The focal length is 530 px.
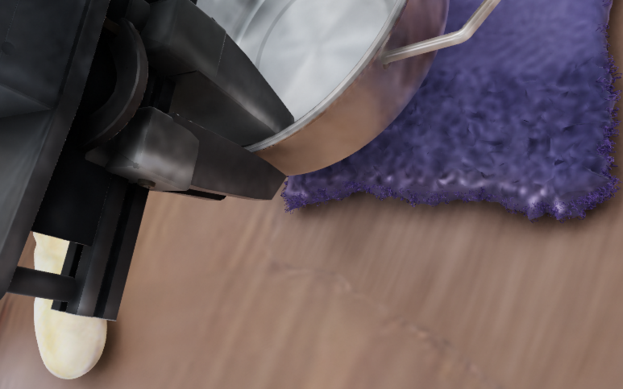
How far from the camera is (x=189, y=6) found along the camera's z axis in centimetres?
11.6

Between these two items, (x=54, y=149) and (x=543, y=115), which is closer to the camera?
(x=54, y=149)

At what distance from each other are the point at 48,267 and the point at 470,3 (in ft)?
0.672

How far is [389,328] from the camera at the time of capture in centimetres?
16.9

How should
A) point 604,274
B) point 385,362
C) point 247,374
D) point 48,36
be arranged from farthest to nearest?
point 247,374, point 385,362, point 604,274, point 48,36

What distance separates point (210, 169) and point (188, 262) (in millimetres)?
114

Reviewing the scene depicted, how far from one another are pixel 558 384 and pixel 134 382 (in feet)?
0.542

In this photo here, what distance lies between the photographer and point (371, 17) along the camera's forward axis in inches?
6.62

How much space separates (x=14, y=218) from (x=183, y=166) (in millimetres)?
34

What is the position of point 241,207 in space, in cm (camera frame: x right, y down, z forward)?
(-2.9, 0.5, 21.9)

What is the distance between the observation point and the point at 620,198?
14.6 centimetres

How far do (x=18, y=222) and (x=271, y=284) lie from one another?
0.115 m

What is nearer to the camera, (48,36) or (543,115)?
(48,36)

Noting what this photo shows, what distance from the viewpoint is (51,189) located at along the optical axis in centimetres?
10.1

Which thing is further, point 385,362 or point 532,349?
point 385,362

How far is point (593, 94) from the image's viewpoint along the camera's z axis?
148 mm

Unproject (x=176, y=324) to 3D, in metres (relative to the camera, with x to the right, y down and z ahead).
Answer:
(-0.056, 0.054, 0.217)

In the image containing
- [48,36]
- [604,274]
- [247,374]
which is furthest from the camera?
[247,374]

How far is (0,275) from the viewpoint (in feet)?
0.303

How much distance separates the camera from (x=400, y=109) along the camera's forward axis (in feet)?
0.480

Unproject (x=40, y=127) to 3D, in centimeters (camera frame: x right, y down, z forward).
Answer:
(-5.0, -1.2, 9.8)

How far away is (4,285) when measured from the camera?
0.093 meters
